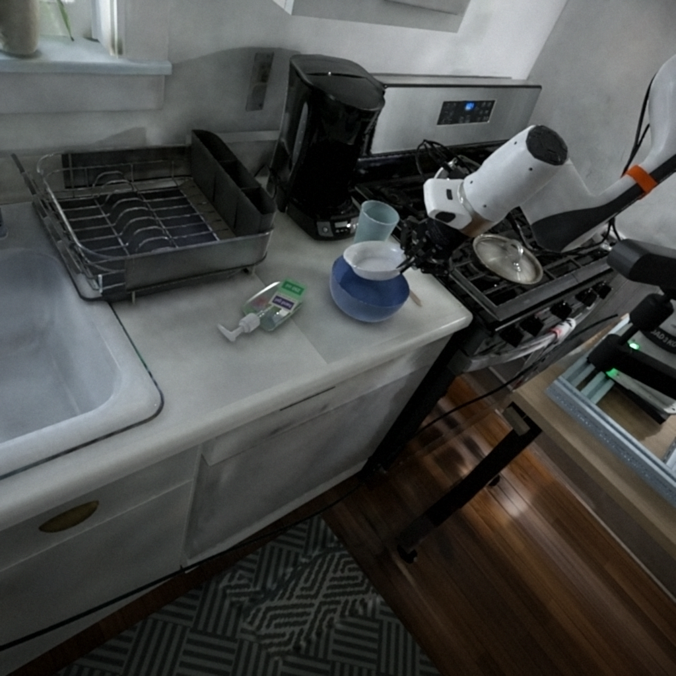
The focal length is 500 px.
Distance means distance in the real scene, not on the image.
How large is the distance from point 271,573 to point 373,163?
48.94 inches

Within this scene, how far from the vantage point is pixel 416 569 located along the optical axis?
1.66 meters

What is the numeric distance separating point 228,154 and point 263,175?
255mm

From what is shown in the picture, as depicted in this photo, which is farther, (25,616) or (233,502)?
(233,502)

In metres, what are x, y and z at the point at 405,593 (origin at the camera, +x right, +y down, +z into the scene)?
(0.217, 0.818, 1.593)

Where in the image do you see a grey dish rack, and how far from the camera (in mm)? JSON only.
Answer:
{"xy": [234, 257], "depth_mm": 942}

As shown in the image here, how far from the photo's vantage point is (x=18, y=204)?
94.9 cm

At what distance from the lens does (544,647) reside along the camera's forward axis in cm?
160.4

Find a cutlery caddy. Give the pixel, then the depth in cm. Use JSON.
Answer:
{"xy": [234, 188], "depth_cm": 96.6}

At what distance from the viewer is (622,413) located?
1.12 m

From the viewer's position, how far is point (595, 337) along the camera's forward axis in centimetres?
129.3

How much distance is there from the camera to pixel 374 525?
1717 mm

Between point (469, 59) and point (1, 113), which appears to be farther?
point (469, 59)

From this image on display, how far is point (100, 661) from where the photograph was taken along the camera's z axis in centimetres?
125.2

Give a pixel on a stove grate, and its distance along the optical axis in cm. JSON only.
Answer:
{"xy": [502, 312], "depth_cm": 114.3}

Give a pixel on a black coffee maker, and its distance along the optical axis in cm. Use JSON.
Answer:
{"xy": [305, 140], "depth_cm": 107.9}

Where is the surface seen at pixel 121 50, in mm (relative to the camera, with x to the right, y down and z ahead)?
(-396, -526, 909)

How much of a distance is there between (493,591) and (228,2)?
183.1 centimetres

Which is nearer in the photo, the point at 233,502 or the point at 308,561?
the point at 233,502

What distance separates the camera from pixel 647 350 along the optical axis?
1.07 meters

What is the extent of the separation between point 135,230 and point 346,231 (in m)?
0.47
